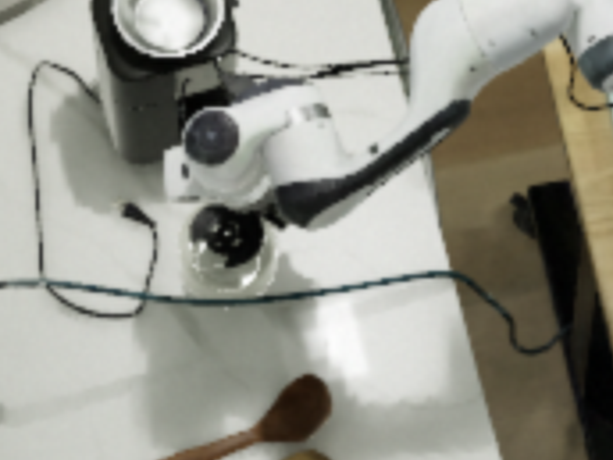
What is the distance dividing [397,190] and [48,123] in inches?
18.22

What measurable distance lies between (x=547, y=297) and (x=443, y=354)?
3.418 ft

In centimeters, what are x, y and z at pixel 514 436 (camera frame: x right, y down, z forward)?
(31.8, 31.5, 544.4)

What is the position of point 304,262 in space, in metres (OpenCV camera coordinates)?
(-0.002, 0.041, 4.566)

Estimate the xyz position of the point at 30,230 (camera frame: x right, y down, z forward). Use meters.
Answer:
(-0.354, 0.000, 4.585)

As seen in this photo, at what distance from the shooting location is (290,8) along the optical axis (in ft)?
15.458

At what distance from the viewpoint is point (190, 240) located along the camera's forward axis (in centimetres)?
447.3

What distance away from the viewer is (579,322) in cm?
519.0

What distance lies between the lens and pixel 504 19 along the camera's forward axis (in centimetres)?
410.1

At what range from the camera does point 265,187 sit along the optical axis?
431.6 cm

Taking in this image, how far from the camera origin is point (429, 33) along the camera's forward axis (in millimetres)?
4134

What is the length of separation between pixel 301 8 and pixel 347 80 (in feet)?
0.395

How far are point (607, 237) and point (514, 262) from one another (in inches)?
30.57

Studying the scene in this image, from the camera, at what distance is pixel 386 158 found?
163.71 inches

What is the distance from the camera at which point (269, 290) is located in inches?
179.15

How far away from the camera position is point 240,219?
448.7 centimetres
